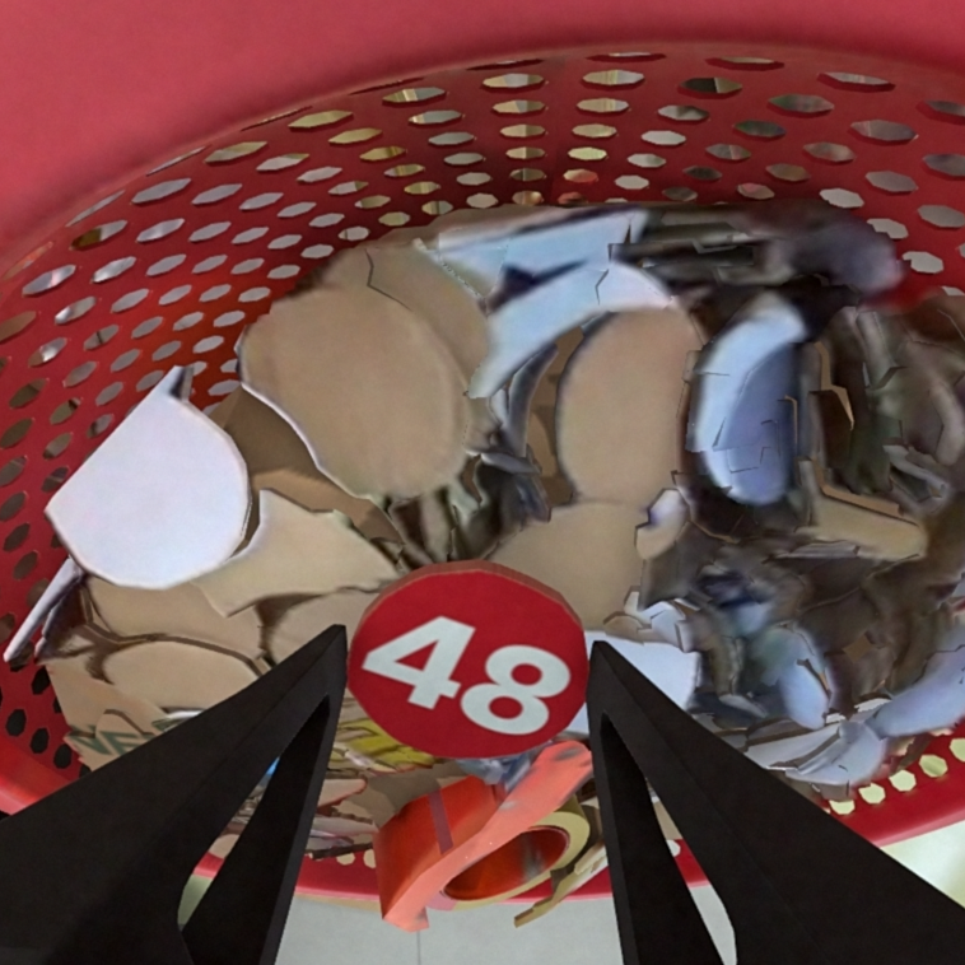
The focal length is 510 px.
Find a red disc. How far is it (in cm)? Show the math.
Pixel: (434, 691)
Opposite edges: (347, 658), (588, 658)
Size in pixels = 588 - 347 = 241 px
True size ≈ 5.3 cm
Distance = focal length * true size / size in pixels = 510 * 5.3 / 241 = 11.2 cm
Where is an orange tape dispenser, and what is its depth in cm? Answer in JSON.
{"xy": [476, 835], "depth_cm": 22.6}
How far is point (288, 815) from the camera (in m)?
0.09
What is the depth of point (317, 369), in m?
0.14
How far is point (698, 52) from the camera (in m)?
0.07
